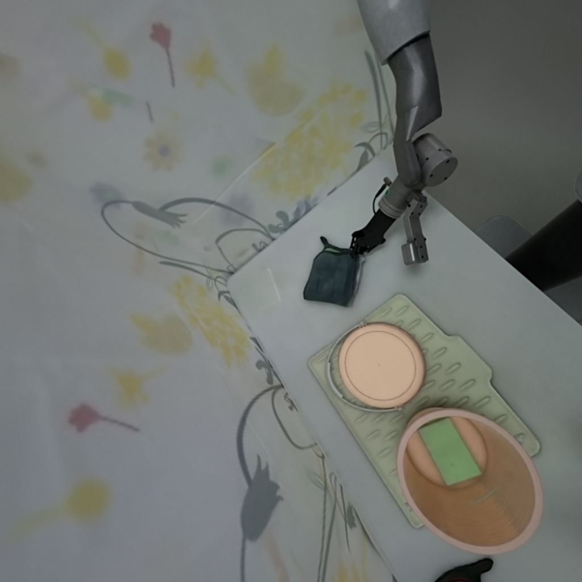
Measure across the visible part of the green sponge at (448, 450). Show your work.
True size ≈ 7.0 cm
Edge pixels: (432, 459), (464, 442)
Apparent size = √((464 − 432)² + (459 − 442)²) = 36 px
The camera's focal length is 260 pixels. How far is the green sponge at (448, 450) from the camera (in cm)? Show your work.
Distance = focal length × true size / apparent size = 260 × 7.0 / 36 = 50.6 cm
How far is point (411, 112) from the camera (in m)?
0.420
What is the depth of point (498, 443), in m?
0.450
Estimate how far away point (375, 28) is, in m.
0.387
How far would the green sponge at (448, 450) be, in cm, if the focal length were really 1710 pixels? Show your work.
Distance = focal length × true size / apparent size = 1710 × 7.0 / 36 = 332.5 cm
